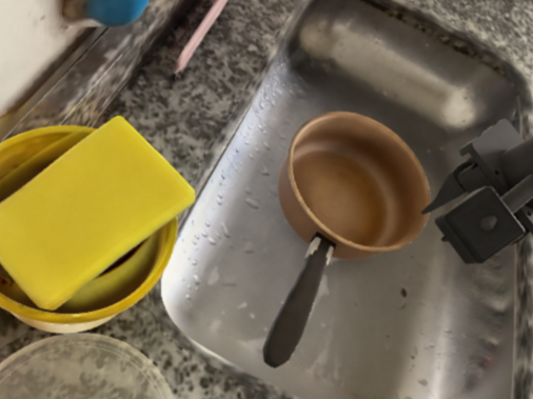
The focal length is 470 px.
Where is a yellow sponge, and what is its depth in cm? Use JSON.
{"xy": [60, 213], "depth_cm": 26.0}
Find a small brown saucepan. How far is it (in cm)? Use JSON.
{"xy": [357, 199], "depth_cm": 61.4}
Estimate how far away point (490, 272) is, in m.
0.531
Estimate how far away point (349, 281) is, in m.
0.557
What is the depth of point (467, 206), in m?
0.330
